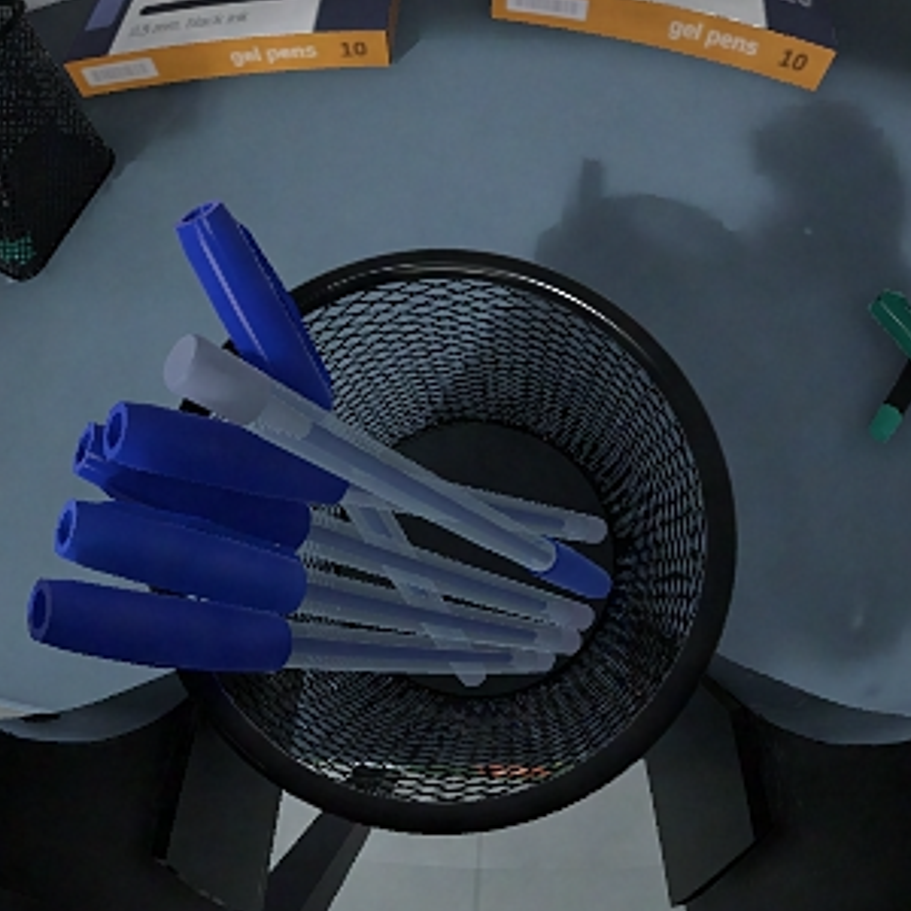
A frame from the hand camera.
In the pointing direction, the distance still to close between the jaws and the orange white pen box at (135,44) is 21.8 centimetres.
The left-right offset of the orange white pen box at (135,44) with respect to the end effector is 15.0 centimetres to the left.
